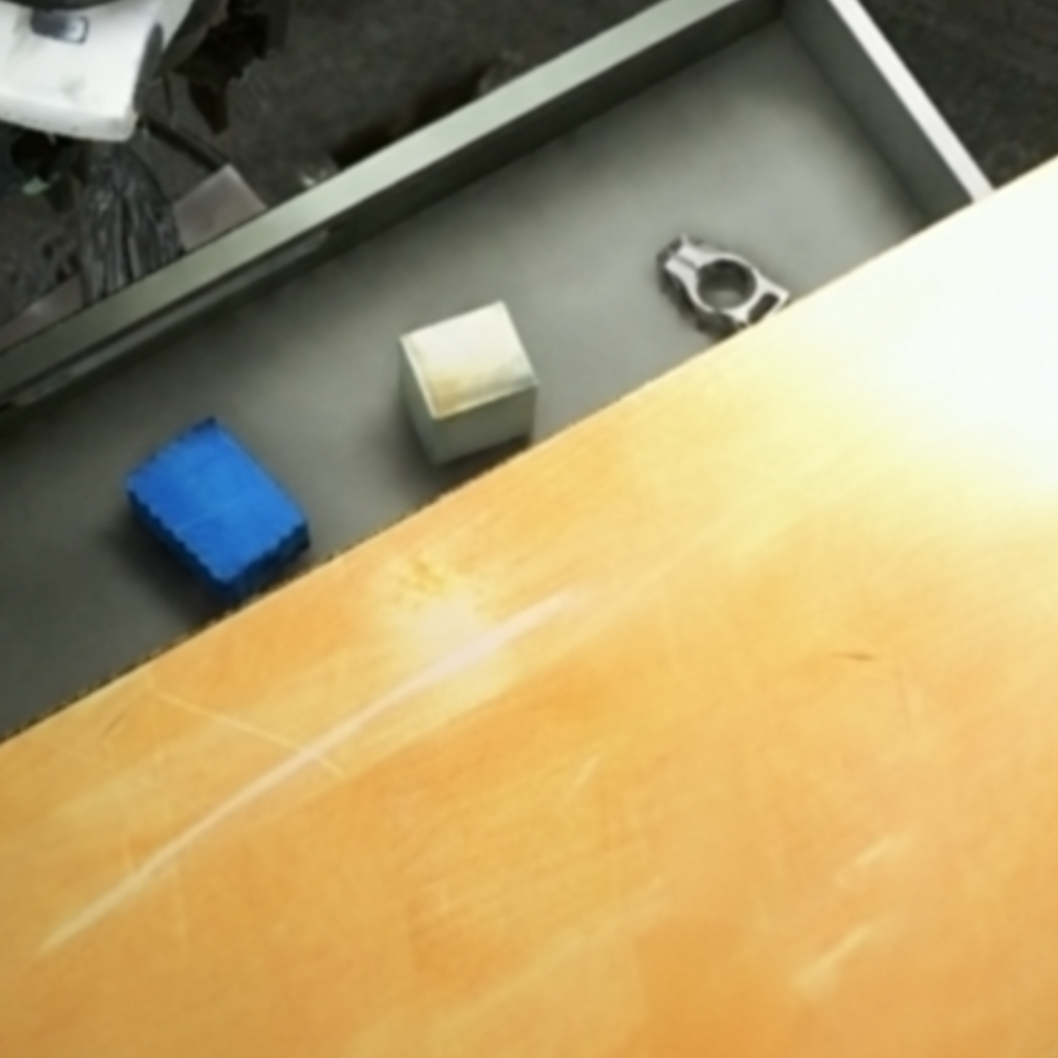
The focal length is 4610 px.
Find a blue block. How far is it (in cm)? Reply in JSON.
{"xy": [199, 512], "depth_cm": 184.3}
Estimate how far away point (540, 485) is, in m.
1.66
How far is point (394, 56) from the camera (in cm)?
273.0
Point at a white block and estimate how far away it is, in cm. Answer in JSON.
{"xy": [460, 404], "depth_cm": 184.7}
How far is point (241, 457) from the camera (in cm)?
185.4
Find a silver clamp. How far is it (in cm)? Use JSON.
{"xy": [683, 269], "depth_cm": 191.8}
